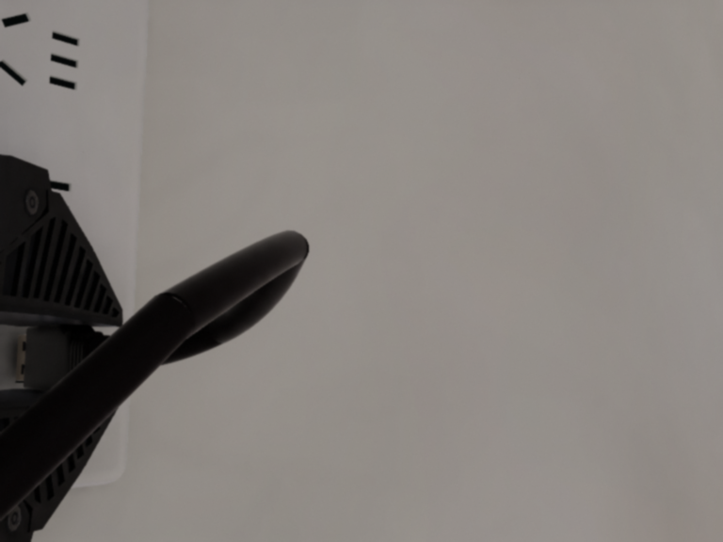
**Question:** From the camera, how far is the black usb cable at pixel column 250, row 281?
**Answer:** 3.7 in

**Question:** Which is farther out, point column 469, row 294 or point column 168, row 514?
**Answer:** Point column 469, row 294

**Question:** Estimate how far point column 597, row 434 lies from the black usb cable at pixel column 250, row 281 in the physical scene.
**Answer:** 15.5 in

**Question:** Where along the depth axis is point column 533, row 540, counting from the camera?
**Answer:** 15.6 in

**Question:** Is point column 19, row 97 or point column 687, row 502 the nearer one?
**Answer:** Point column 19, row 97

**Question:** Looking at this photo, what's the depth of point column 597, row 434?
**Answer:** 17.6 in

